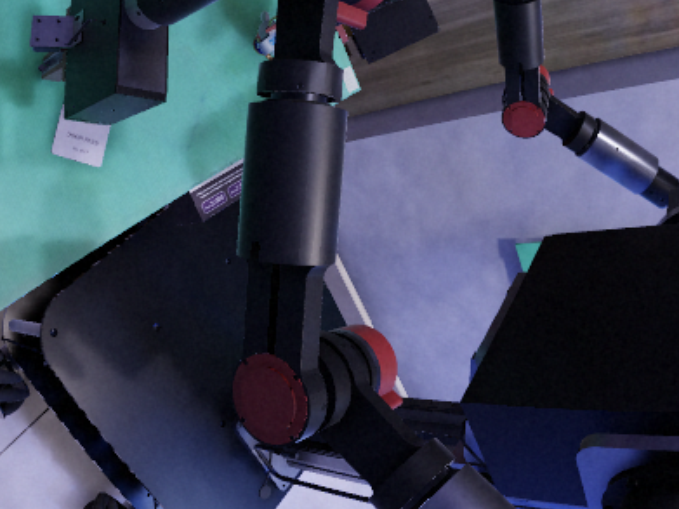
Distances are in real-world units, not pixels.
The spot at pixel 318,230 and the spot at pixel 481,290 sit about 1144 mm from each other.
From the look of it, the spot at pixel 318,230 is 347 mm from the camera.
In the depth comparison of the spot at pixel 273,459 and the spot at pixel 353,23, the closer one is the spot at pixel 353,23.
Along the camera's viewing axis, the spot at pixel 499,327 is 656 mm out.
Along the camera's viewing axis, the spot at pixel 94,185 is 567 mm out.
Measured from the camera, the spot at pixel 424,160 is 1301 mm away.
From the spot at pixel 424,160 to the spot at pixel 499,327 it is 702 mm.
